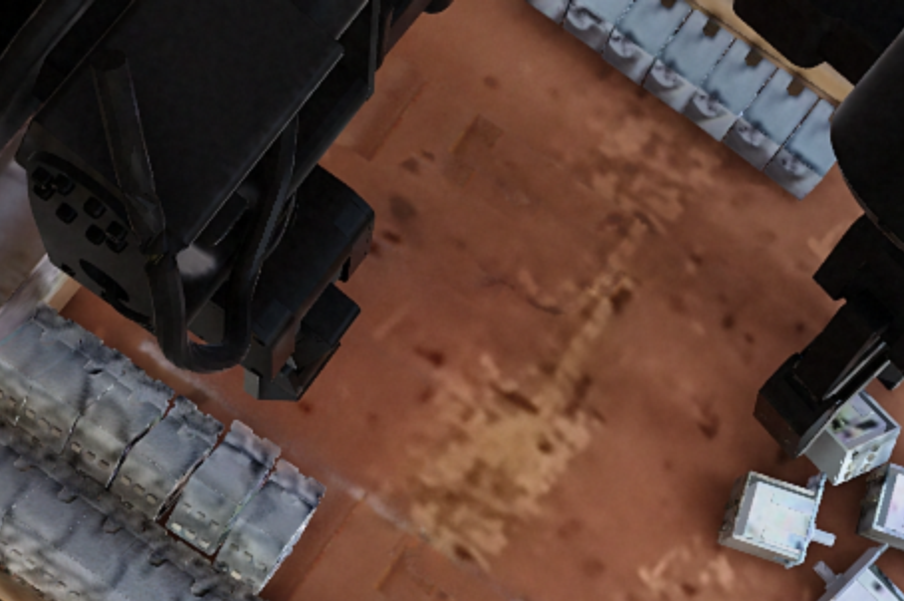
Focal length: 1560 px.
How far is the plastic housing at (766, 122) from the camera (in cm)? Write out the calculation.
Real size ~ 3.7 cm
Edge pixels: (740, 156), (789, 95)
Apparent size = sqrt((789 - 740)**2 + (156 - 95)**2) = 78 px
Depth = focal length * real size / apparent size = 1560 * 3.7 / 78 = 74.0 cm
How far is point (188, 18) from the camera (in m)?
0.343
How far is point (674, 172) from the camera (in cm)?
71.9
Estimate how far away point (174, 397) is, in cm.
67.4
